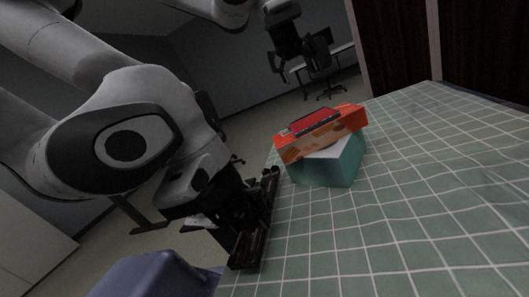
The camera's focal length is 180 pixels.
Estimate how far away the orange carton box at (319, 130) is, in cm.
41.8
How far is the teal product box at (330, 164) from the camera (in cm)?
40.3
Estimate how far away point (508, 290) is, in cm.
19.5
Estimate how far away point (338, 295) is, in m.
0.249
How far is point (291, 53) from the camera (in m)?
0.513
